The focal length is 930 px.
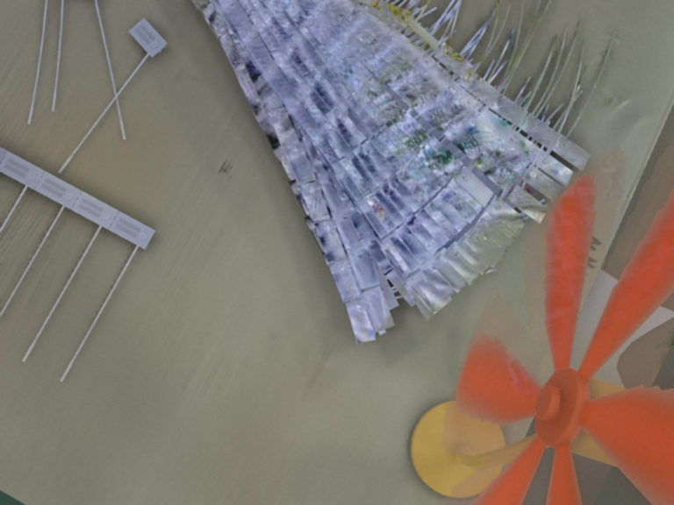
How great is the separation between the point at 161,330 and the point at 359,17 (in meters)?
0.346

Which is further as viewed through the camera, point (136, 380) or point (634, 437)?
point (136, 380)

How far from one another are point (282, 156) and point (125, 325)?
0.217 meters

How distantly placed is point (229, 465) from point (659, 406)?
448 millimetres

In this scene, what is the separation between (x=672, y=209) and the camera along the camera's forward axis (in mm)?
594

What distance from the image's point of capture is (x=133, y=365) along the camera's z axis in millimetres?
866

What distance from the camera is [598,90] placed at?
0.955m

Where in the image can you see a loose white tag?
[148,41]

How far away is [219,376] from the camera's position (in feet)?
2.867

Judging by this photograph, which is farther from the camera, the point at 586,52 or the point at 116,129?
the point at 586,52

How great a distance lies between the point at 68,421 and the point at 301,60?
0.394m

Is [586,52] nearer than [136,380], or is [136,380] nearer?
[136,380]

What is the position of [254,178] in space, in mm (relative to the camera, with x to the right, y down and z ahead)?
(-80, -72, 902)

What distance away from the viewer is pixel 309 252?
89.9 centimetres

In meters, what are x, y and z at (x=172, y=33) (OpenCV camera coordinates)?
(-0.161, -0.215, 0.912)

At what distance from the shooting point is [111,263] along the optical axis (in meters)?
0.876

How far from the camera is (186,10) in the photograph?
3.006 ft

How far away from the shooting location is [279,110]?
88.0 cm
